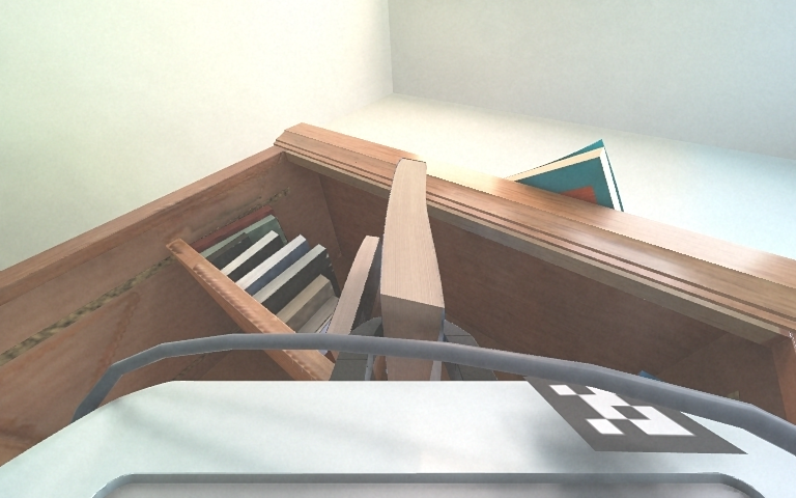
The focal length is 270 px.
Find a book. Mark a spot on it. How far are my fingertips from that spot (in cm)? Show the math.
Where the fingertips would meet: at (406, 324), depth ≈ 20.0 cm
Book: at (405, 258), depth ≈ 15.1 cm
Ahead = object depth - fingertip depth = 15.1 - 20.0 = -4.9 cm
Right of the fingertips ≈ -0.2 cm
Down from the fingertips ≈ -4.9 cm
Straight-line distance = √(ahead² + right² + down²) = √((-4.9)² + (-0.2)² + (-4.9)²) = 6.9 cm
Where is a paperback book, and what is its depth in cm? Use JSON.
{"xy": [568, 172], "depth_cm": 33.4}
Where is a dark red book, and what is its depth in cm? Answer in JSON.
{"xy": [263, 213], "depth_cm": 51.5}
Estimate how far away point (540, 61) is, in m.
1.492
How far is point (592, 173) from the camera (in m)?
0.320
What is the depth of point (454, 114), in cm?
175.3
